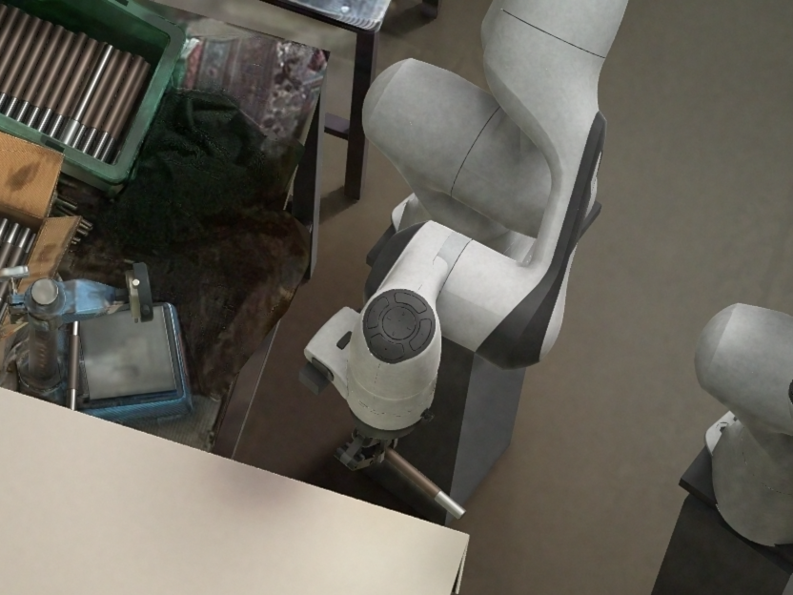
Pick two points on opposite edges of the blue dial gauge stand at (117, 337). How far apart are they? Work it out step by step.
Physical span ~ 17.9 cm
Edges: (15, 353), (178, 328)
Span in the image = sqrt((178 - 15)**2 + (353 - 328)**2) = 165 px
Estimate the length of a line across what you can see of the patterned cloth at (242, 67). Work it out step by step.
Physical span ~ 14.5 cm
Edges: (188, 43), (305, 96)
Span in the image = sqrt((305 - 188)**2 + (96 - 43)**2) = 128 px
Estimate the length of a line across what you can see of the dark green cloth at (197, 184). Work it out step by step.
Physical span ~ 14.3 cm
Edges: (139, 153), (252, 214)
Span in the image = sqrt((252 - 139)**2 + (214 - 153)**2) = 128 px
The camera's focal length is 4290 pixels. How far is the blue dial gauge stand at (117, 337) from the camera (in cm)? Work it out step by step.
Distance from the camera = focal length * physical span / span in the image = 4290 * 17.9 / 165 = 465.4 cm
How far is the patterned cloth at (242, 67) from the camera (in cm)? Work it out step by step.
Distance from the camera = focal length * physical span / span in the image = 4290 * 14.5 / 128 = 486.0 cm
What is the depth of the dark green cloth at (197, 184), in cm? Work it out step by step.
Distance from the camera = focal length * physical span / span in the image = 4290 * 14.3 / 128 = 479.3 cm
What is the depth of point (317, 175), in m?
5.121
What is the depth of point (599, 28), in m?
4.048
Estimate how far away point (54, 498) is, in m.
3.928
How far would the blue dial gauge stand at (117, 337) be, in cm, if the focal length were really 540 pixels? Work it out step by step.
Distance from the camera = focal length * physical span / span in the image = 540 * 17.9 / 165 = 58.6 cm
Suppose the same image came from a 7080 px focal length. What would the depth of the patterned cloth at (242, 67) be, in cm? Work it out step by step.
Distance from the camera = focal length * physical span / span in the image = 7080 * 14.5 / 128 = 802.0 cm
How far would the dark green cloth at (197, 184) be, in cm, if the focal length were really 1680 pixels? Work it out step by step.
Distance from the camera = focal length * physical span / span in the image = 1680 * 14.3 / 128 = 187.7 cm
